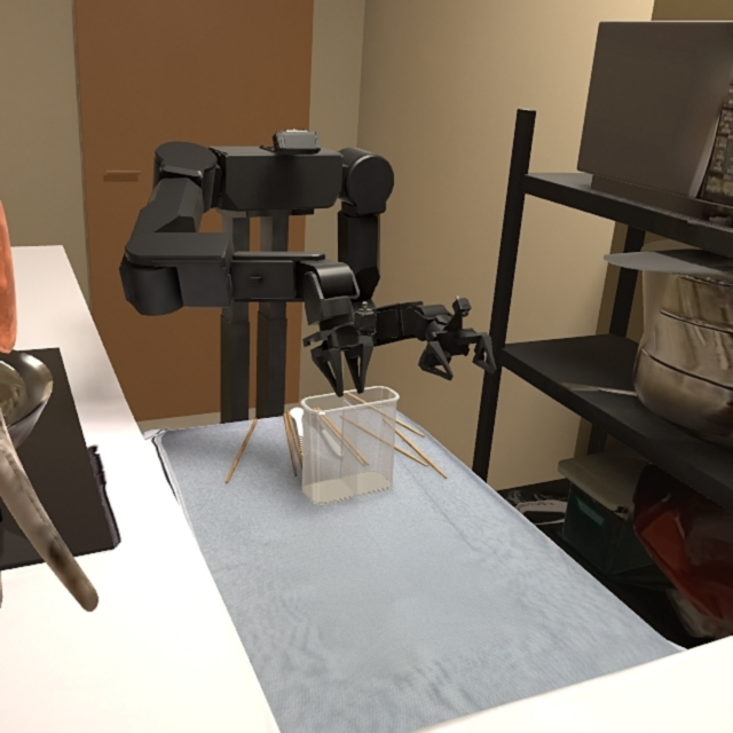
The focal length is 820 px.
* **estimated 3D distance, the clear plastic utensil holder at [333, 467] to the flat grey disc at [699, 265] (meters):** 0.68
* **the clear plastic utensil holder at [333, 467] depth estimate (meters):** 1.27
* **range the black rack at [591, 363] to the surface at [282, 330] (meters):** 0.72
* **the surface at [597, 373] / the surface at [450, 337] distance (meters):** 0.36
